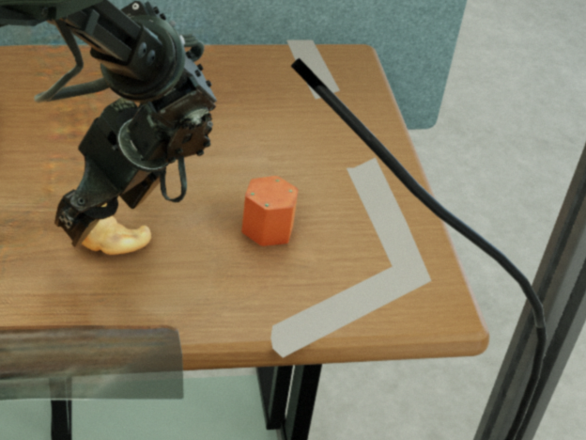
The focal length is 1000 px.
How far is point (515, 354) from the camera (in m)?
0.47
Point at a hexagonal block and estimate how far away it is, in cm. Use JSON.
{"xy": [277, 226], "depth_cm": 79.1}
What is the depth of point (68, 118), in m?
0.91
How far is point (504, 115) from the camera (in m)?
2.16
